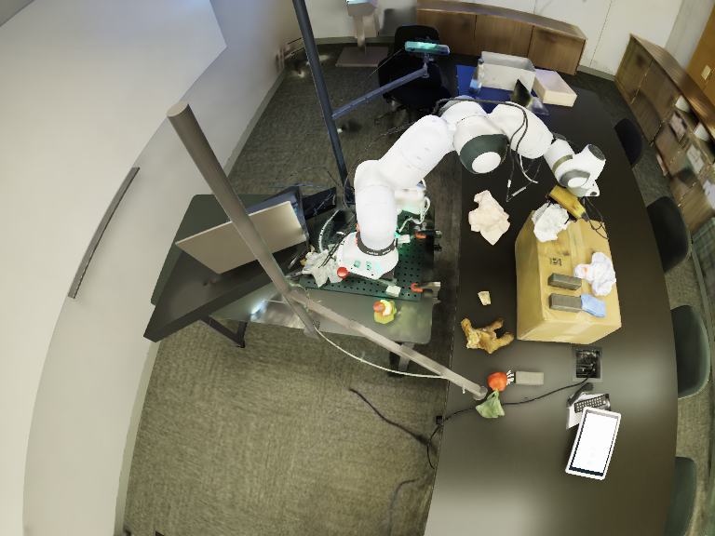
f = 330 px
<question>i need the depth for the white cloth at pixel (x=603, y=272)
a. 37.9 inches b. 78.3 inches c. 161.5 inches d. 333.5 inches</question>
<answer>a</answer>
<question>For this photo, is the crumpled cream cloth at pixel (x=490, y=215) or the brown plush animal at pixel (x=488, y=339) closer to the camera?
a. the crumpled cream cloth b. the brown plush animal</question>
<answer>b</answer>
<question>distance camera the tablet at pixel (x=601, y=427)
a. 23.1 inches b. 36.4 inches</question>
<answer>b</answer>
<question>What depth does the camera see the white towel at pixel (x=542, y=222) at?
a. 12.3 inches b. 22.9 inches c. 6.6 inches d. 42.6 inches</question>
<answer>d</answer>
